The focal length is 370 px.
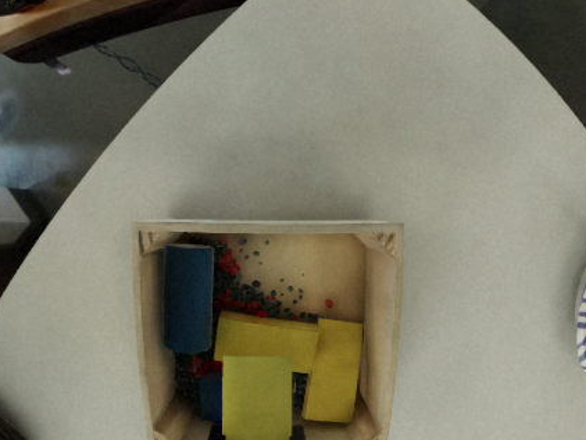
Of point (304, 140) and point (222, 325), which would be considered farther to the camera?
point (304, 140)

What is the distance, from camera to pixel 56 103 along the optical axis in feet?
2.969

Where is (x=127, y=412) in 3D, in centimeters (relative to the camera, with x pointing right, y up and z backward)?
(-11.9, -14.6, -22.7)

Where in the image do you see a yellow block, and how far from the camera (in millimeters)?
[328, 365], 213 millimeters

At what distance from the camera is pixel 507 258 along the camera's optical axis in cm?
24.1

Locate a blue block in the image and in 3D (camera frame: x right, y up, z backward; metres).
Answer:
(197, 312), at (-0.052, -0.052, -0.194)

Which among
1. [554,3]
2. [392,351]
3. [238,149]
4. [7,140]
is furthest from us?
[7,140]

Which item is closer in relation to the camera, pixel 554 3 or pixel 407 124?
pixel 407 124

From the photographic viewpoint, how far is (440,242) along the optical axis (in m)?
0.238

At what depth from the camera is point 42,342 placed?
0.730ft

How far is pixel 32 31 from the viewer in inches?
9.74

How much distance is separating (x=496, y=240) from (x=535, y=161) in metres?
0.072

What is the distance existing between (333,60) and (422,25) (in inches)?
3.09

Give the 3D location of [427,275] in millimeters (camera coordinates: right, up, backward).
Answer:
(91, -39, -237)

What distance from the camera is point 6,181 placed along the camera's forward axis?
899 mm

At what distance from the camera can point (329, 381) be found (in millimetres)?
209

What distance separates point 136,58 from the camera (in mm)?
919

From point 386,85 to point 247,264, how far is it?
0.151 m

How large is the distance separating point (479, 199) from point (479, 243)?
0.103 feet
